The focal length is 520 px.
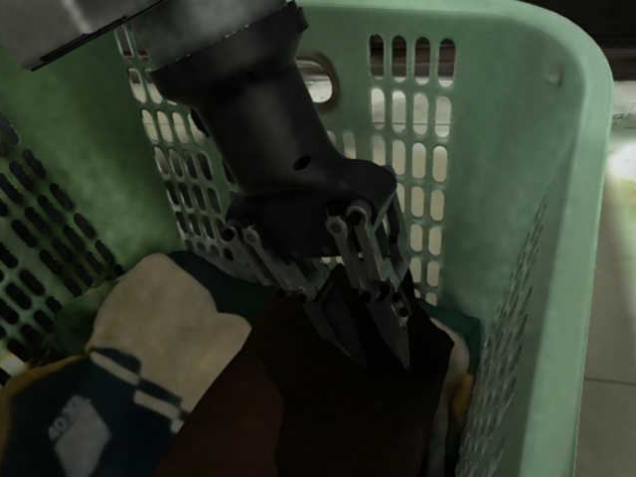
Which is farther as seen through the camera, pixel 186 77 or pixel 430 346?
pixel 430 346

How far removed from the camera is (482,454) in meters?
0.223

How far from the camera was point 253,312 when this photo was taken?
0.464 meters

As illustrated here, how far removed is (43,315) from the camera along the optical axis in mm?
479

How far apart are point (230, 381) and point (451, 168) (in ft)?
0.718

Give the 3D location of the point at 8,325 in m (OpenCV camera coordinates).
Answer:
(-0.239, 0.067, 0.405)

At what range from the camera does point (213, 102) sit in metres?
0.210

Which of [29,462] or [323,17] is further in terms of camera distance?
[29,462]

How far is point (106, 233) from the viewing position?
47.9cm

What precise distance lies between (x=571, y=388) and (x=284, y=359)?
266 millimetres

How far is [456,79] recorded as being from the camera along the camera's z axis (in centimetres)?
30.1

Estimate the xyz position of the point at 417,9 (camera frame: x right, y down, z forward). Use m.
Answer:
(0.055, -0.127, 0.287)

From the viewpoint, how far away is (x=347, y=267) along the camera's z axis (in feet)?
0.797

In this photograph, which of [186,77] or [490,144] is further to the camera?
[490,144]

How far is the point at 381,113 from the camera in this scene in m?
0.798

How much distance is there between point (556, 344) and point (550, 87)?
159mm

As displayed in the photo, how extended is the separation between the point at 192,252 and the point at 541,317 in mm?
397
